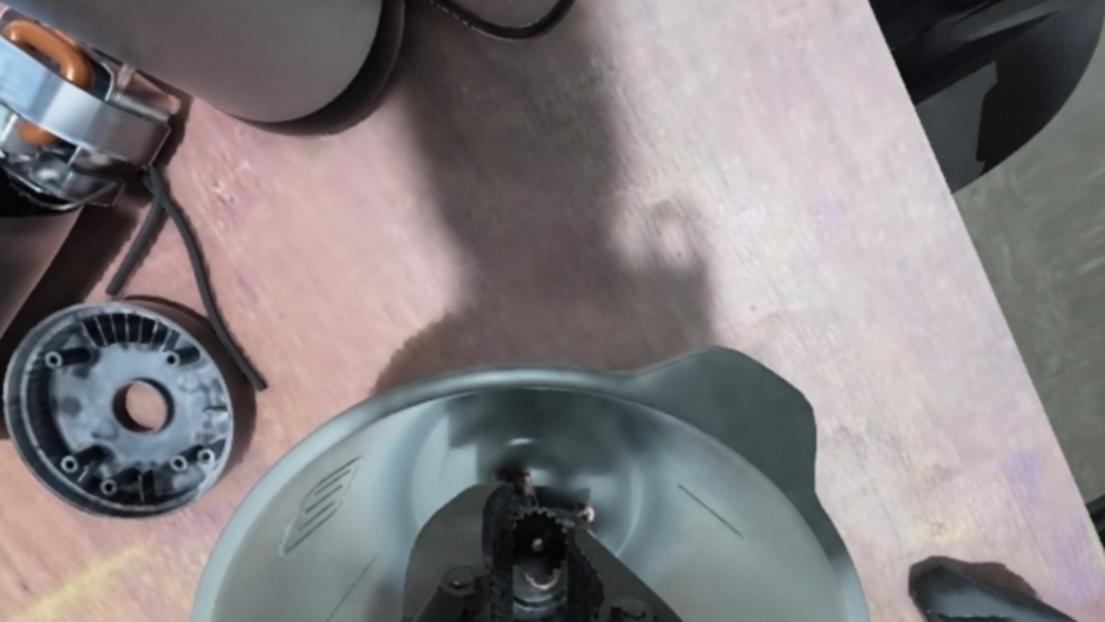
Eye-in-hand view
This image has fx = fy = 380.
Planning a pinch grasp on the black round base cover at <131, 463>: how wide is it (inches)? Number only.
4.3
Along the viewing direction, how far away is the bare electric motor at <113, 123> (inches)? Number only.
5.8
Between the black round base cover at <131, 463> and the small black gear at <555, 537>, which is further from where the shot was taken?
black round base cover
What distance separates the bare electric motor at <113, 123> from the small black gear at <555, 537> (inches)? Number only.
9.0
